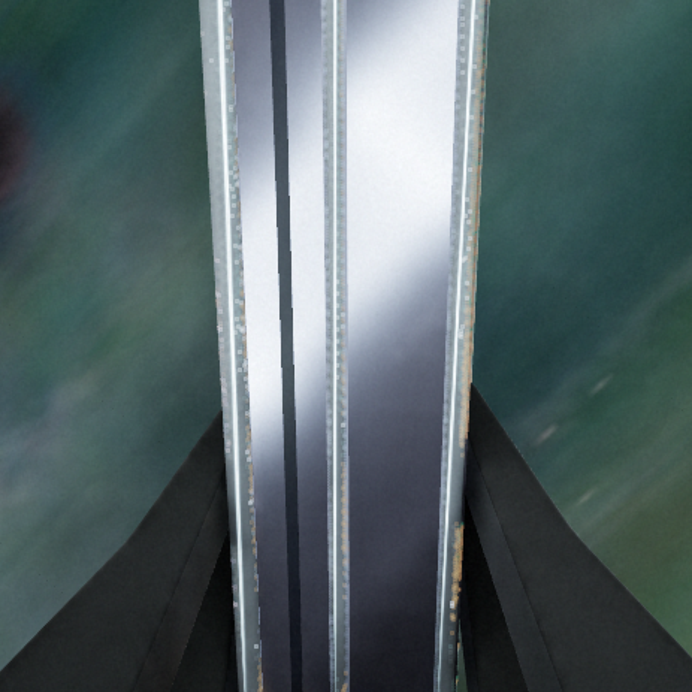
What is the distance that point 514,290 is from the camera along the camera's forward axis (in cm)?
14.6

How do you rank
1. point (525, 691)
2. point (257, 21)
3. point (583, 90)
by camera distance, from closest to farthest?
point (257, 21), point (525, 691), point (583, 90)

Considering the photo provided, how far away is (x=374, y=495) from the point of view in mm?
77

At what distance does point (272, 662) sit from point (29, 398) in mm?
105

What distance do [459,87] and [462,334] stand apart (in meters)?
0.027

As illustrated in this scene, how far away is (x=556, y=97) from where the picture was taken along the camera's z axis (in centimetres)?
13.2

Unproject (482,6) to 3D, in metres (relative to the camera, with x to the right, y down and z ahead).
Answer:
(0.014, -0.034, 0.060)

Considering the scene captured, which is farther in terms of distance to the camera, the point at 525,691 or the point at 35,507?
the point at 35,507

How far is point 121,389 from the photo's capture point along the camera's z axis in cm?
15.6

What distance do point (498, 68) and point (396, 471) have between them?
98 mm

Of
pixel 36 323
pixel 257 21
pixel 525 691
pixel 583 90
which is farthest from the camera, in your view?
pixel 36 323

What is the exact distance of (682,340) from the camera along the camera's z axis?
0.148 meters

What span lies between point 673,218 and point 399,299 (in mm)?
102

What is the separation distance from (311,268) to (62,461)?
0.403 ft

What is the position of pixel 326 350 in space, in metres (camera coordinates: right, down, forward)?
(-0.002, 0.000, 0.071)

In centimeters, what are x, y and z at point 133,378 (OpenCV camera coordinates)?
(-5.3, 0.8, 15.5)

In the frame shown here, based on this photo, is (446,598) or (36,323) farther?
(36,323)

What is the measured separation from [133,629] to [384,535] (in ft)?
0.104

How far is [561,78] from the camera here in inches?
5.15

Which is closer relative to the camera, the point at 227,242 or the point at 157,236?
the point at 227,242

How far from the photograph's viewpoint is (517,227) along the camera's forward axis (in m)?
0.141

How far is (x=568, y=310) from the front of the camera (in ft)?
0.482

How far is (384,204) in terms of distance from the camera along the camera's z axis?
0.219 ft
